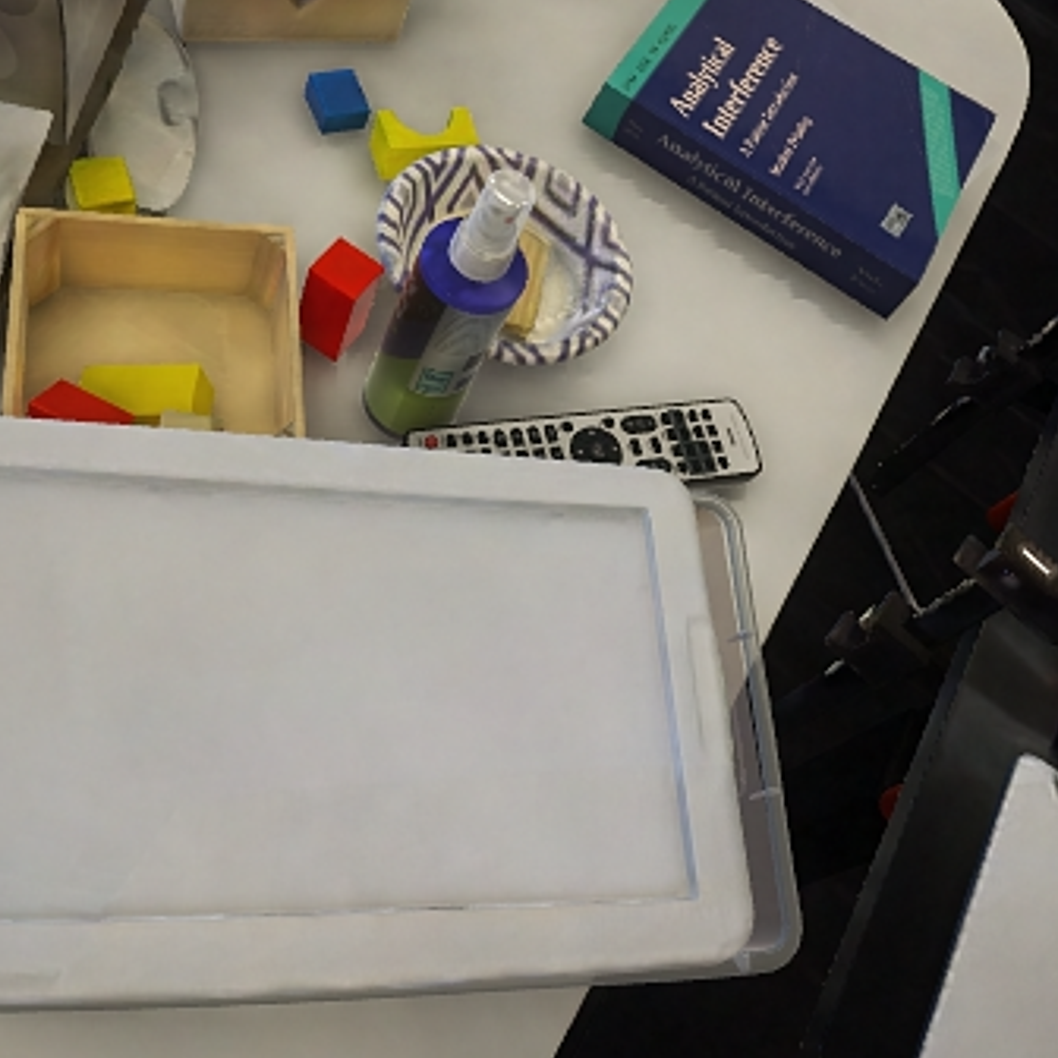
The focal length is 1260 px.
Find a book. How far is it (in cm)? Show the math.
Position in the image: (741, 143)
Edges: (648, 28), (947, 221)
Span in pixels = √((947 - 648)² + (221 - 28)²) = 356 px
True span ≈ 23.5 cm
Distance = focal length × true span / span in pixels = 1260 × 23.5 / 356 = 83.2 cm
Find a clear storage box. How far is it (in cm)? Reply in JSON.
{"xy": [763, 873], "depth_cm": 50.6}
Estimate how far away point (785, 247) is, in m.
0.830
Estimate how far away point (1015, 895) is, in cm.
48.2
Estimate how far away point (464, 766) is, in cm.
47.5
